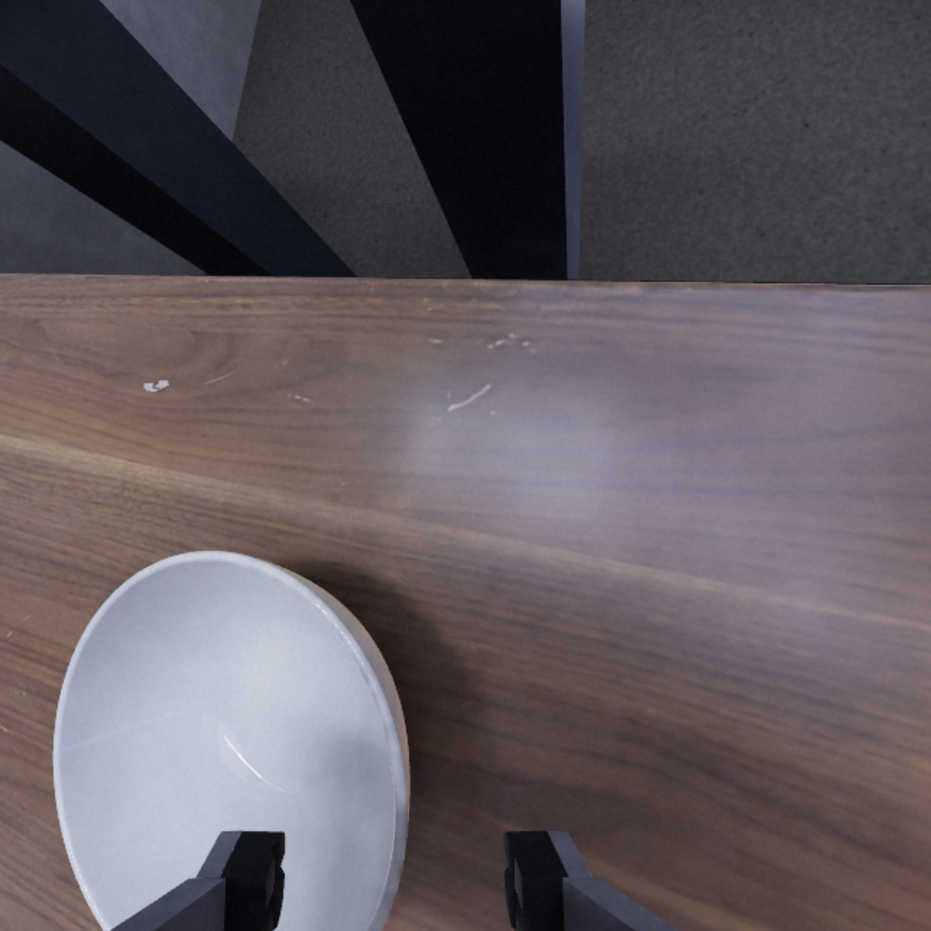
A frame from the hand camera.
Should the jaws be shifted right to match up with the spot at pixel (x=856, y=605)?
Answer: yes
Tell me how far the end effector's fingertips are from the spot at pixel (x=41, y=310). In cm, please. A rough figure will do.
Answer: 36 centimeters
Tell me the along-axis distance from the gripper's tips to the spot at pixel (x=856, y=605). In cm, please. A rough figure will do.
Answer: 4 centimeters
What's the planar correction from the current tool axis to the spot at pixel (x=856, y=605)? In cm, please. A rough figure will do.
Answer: 15 centimeters to the right and 5 centimeters up
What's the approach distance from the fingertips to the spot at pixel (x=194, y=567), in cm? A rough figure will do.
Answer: 6 centimeters
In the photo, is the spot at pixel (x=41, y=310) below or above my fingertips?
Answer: above
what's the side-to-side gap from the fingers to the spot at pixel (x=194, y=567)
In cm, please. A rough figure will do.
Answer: 7 centimeters to the left
